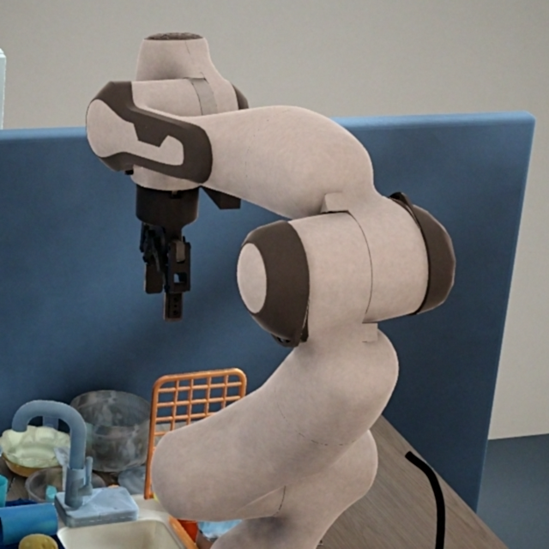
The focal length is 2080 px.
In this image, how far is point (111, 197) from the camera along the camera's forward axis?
9.659ft

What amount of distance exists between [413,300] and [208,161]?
0.27m

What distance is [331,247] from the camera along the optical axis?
1.98 metres

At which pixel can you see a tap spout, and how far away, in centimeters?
(79, 429), 255.2 centimeters

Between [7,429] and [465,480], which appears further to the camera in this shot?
[465,480]

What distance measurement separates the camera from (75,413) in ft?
8.37

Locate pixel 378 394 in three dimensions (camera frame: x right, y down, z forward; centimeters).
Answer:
(10.1, 11.6, 201.8)

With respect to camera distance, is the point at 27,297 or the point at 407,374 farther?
the point at 407,374

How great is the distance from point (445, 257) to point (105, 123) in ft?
1.50

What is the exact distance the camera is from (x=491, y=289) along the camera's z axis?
325.8 cm

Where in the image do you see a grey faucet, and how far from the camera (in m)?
[79,512], 2.580 m

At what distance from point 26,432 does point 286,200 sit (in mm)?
1035

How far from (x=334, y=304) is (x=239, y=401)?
261 millimetres

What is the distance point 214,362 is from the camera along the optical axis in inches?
122.68

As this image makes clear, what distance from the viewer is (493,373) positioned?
3324 millimetres

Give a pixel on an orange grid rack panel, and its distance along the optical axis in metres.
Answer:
(155, 392), 2.602 metres

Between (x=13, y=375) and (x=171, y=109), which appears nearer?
(x=171, y=109)

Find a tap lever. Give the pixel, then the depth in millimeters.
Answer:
[88,488], 2586 millimeters

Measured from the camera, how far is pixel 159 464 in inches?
86.89

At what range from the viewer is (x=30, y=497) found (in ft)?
9.25

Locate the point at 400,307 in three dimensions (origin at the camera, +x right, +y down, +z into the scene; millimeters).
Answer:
(122, 32, 2021)
